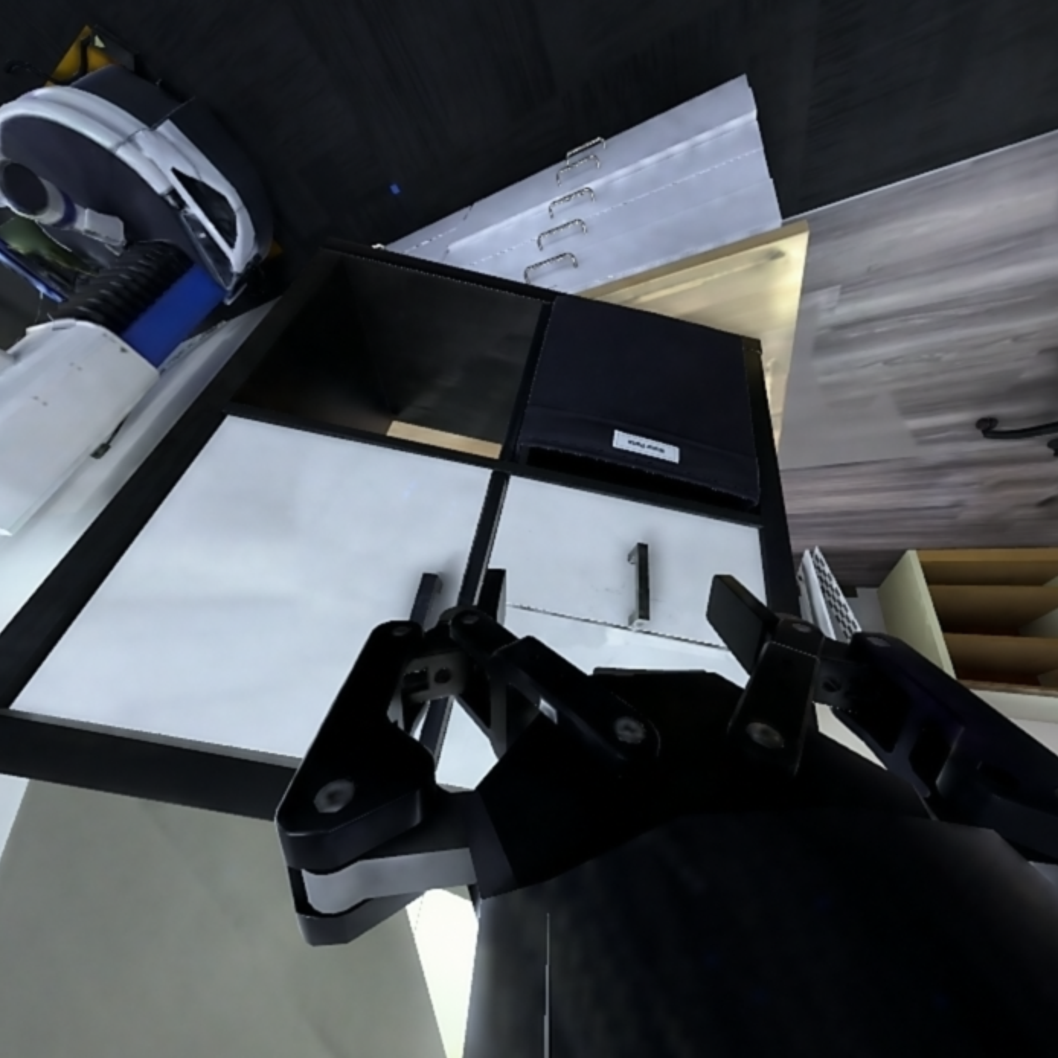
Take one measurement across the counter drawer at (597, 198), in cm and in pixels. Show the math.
Physical span ≈ 74.9 cm
Endpoints: (445, 259), (760, 133)
Span in the image = √((760 - 445)² + (259 - 133)²) = 339 px
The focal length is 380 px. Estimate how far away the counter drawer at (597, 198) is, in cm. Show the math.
Distance from the camera = focal length × physical span / span in the image = 380 × 74.9 / 339 = 84.0 cm
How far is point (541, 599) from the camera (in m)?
0.415
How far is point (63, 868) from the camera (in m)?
0.625
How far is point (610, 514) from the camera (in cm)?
47.7
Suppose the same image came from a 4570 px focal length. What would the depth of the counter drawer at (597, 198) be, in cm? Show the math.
Distance from the camera = focal length × physical span / span in the image = 4570 × 74.9 / 339 = 1009.7 cm
